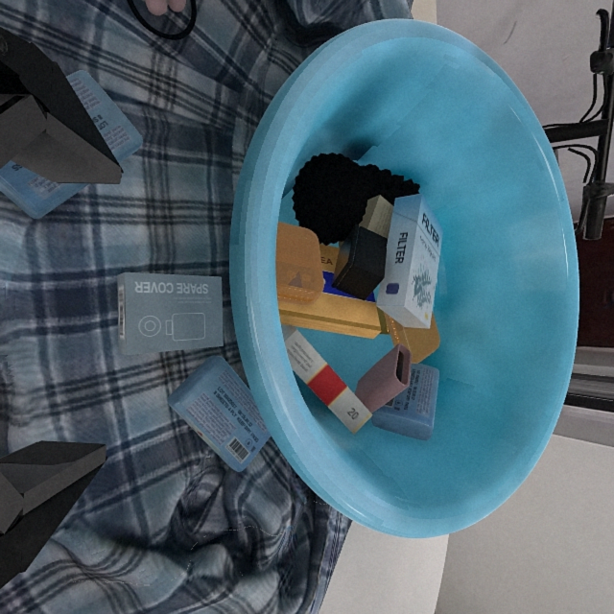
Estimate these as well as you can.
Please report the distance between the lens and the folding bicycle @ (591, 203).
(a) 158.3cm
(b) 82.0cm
b
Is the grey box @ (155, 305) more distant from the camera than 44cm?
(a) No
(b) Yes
a
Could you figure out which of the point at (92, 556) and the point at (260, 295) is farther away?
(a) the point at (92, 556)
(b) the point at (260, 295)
a
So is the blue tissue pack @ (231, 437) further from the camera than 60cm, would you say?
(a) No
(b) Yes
a
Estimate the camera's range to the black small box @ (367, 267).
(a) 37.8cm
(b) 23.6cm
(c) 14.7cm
b
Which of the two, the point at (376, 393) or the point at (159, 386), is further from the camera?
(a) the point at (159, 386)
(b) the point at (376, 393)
b
